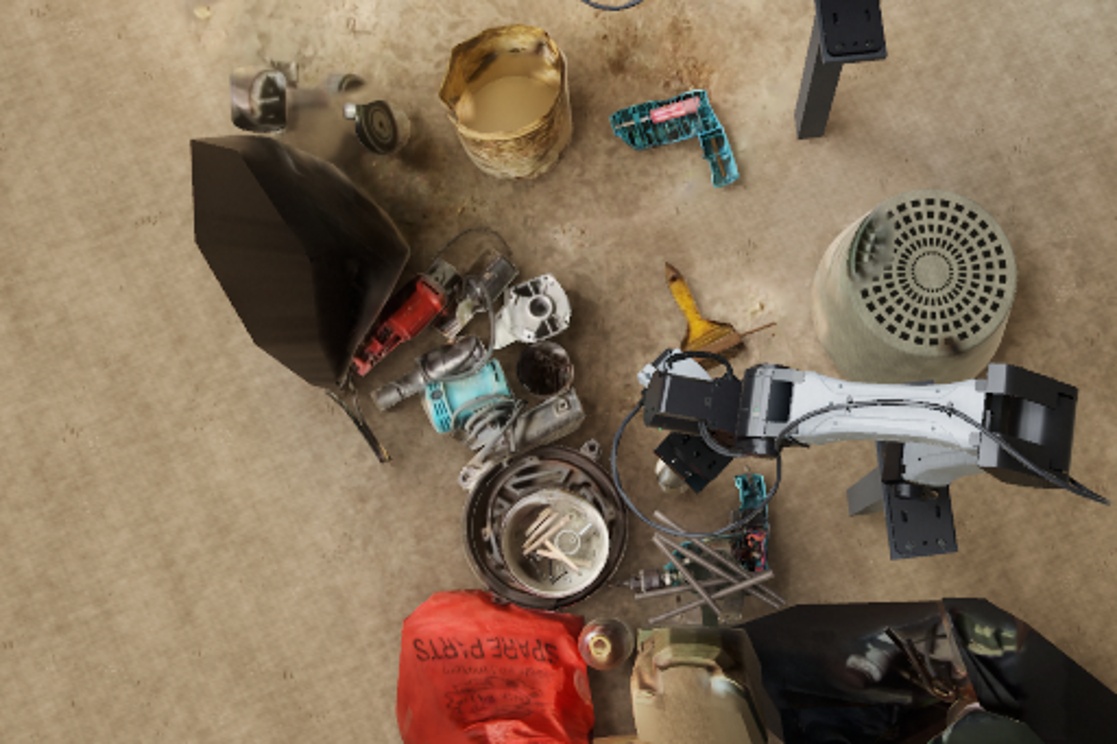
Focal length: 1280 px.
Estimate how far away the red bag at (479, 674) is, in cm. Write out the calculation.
True size ≈ 28.2 cm
Endpoints: (399, 674), (586, 674)
Apparent size = 586 − 399 = 187 px
Depth = focal length × true size ÷ apparent size = 1280 × 28.2 ÷ 187 = 193.0 cm
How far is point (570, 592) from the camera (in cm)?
190.5
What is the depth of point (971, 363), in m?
1.950
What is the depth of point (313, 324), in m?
1.808
